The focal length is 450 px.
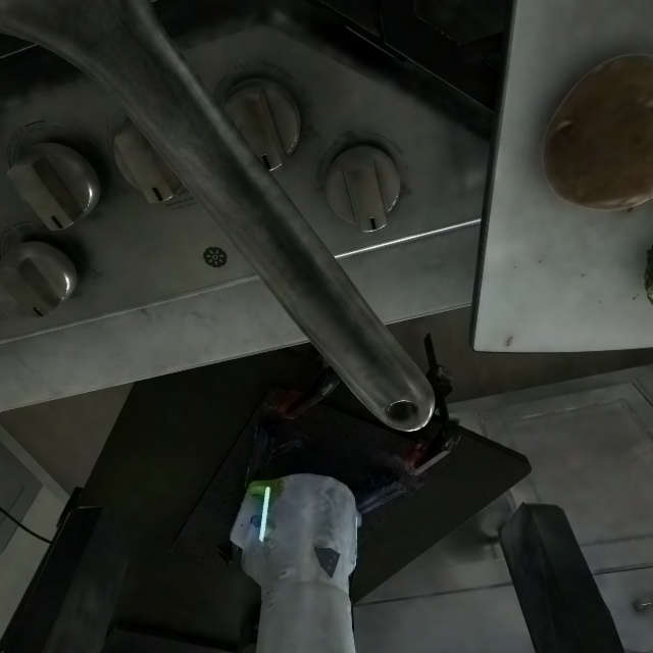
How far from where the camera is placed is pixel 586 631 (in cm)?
7.3

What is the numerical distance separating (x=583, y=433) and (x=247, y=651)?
3.537 feet

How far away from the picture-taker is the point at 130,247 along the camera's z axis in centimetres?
30.5

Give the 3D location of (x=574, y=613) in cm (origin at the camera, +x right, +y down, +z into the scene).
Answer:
(4.2, 4.8, 7.6)

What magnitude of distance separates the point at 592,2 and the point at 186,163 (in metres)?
0.188

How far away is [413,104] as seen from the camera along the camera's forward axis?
0.834 ft

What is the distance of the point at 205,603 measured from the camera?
0.953 meters

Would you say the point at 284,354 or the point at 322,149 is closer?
the point at 322,149

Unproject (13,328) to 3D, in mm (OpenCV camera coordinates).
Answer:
(-239, 1, 346)

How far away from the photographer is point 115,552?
98mm

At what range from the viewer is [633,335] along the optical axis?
0.956 feet

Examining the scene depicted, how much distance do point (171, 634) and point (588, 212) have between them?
1.189 metres

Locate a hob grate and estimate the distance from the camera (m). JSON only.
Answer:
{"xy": [478, 74], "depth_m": 0.217}

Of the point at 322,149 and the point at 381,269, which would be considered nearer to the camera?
the point at 322,149

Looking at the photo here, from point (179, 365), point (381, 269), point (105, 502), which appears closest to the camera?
point (381, 269)

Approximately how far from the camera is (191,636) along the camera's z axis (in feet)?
3.400

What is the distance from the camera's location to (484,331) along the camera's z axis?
0.950 feet

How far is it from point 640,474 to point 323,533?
105.3 cm

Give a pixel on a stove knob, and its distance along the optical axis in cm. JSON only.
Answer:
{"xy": [79, 189], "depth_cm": 25.6}
